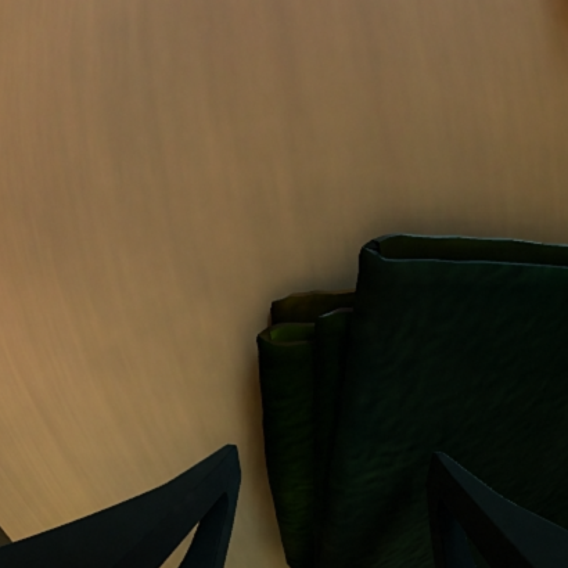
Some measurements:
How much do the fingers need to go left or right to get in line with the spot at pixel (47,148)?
left 4.2 inches
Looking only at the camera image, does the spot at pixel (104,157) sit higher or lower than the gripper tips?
higher
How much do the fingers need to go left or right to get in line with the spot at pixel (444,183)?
right 1.3 inches
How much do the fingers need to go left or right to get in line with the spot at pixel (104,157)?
left 3.1 inches
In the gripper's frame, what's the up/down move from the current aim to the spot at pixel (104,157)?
up 3.7 inches
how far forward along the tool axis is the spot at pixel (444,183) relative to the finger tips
1.4 inches
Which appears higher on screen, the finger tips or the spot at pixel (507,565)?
the finger tips
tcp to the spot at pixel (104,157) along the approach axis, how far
1.1 inches
